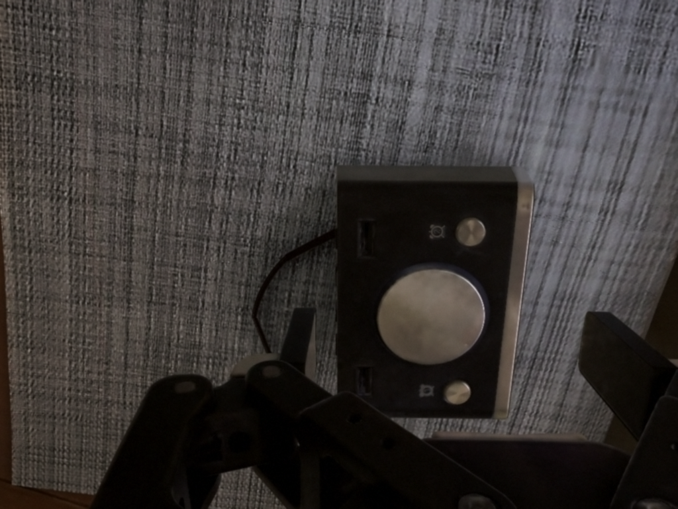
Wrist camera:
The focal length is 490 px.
What distance is the surface at (562, 307) from the camera at? Give it in cm.
Answer:
24.9
How much is the distance from the power cord located at (319, 240) to the black box located at (432, 328)? Give it in cm.
Answer:
7.8
Please identify which of the power cord located at (319, 240) and the black box located at (432, 328) is nearest the camera.
Answer:
black box
Ranking the surface at (36, 433) and the surface at (358, 488) by distance from the camera, which comes out farther?
Answer:
surface at (36, 433)
The surface at (302, 36) vs the surface at (298, 508): is the first one farther from the camera? True or false?
Answer:
true
